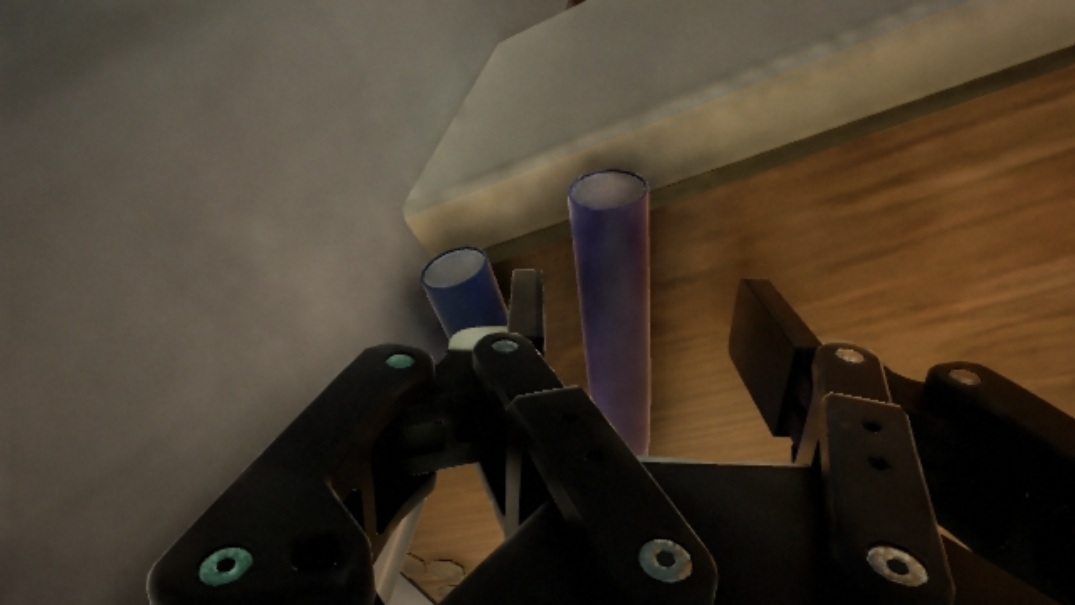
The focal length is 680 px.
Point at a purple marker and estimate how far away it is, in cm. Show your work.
Position in the image: (602, 249)
Endpoints: (581, 313), (649, 312)
Size in pixels = sqrt((649 - 581)**2 + (313 - 312)**2) = 68 px
Real size ~ 1.7 cm
Depth = focal length * real size / size in pixels = 680 * 1.7 / 68 = 17.0 cm
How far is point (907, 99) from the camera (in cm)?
14.7
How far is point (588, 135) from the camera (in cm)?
16.8
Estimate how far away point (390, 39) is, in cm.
21.4
